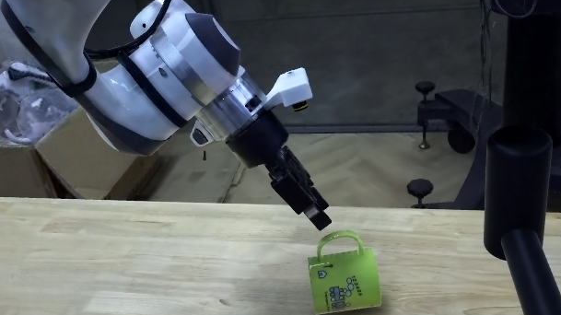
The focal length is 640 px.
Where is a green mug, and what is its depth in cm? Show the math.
Pixel: (331, 286)
Endpoints: (337, 231), (348, 310)
Size in the image = sqrt((348 - 337)^2 + (310 - 231)^2) = 80 px
Actual size ≈ 11.5 cm
Depth = focal length * actual size / size in the image = 640 * 11.5 / 80 = 92.0 cm
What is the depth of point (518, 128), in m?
0.333
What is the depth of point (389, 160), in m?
2.708
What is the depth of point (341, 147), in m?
2.855
